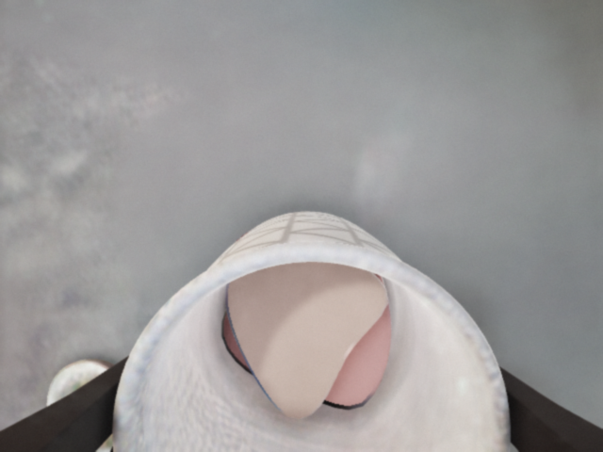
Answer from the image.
Q: Say how far the surface at (x=97, y=79) is from the surface at (x=548, y=219).
A) 4.1 inches
B) 8.6 inches
A: B
Q: Say how far the surface at (x=191, y=28) is from the surface at (x=301, y=109).
A) 1.5 inches
B) 2.4 inches
C) 3.8 inches
A: B
Q: Say how far the surface at (x=448, y=14) is from the surface at (x=267, y=76).
A) 1.9 inches
B) 3.4 inches
C) 0.6 inches
D) 1.1 inches
A: B
